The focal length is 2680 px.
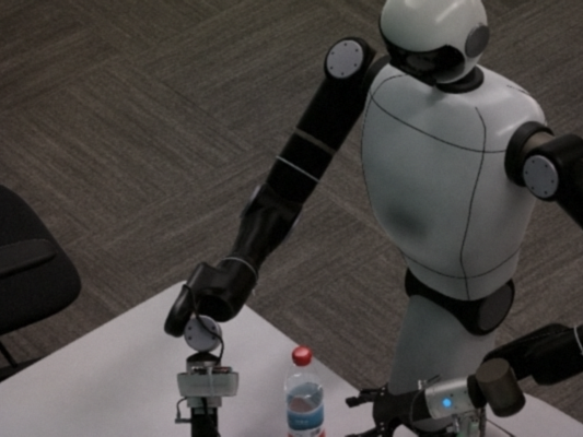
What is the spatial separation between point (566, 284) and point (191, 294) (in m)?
1.779

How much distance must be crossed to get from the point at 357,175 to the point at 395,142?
72.85 inches

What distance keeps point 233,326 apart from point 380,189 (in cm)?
43.5

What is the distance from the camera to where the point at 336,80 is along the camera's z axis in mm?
4574

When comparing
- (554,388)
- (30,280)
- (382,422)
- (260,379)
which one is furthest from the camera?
(554,388)

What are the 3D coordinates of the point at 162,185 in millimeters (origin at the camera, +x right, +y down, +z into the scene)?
(-303, -78, 6299)

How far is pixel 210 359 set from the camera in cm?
434.7

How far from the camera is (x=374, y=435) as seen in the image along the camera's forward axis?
4.366 metres

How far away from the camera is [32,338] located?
589.6 centimetres

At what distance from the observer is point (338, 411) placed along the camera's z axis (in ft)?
15.042

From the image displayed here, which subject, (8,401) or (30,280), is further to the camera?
(30,280)

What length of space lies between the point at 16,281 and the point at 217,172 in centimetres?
111.1

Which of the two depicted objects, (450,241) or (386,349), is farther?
(386,349)

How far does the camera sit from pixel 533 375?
14.061 feet

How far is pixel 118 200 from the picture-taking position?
20.540ft

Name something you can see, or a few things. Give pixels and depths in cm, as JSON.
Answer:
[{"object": "clear water bottle", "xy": [312, 403], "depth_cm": 440.2}]

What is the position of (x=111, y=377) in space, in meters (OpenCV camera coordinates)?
(-0.314, 0.277, 4.674)

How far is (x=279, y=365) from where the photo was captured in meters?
4.681
